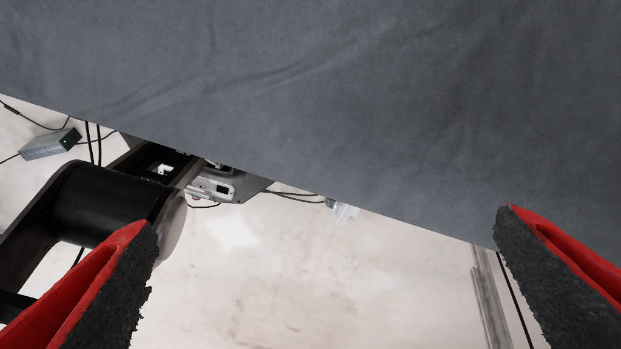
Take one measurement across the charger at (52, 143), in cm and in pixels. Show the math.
True size: about 24.5 cm
Endpoints: (18, 152), (81, 136)
Apparent size = sqrt((81 - 18)^2 + (152 - 136)^2) = 65 px
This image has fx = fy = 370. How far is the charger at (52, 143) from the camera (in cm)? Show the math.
Distance from the camera = focal length * true size / apparent size = 370 * 24.5 / 65 = 139.5 cm
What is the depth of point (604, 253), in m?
0.28
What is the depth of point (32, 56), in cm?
23.8
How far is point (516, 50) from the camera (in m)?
0.20
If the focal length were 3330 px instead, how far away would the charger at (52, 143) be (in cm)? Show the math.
Distance from the camera = focal length * true size / apparent size = 3330 * 24.5 / 65 = 1255.2 cm
